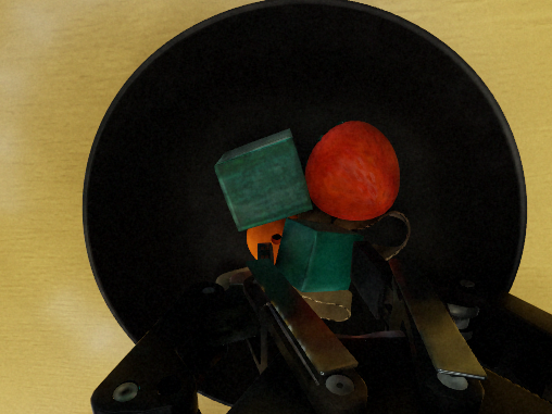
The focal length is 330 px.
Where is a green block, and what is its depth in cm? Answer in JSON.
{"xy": [260, 180], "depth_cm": 15.4}
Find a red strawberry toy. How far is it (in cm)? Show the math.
Location: (364, 186)
Opposite edges: (352, 120), (352, 220)
Size in the image = 220 - 120 = 100 px
True size ≈ 4.4 cm
Depth = focal length · true size / size in the image = 330 · 4.4 / 100 = 14.5 cm
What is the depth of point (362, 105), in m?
0.16
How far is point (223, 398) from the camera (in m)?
0.16
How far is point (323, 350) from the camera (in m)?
0.07
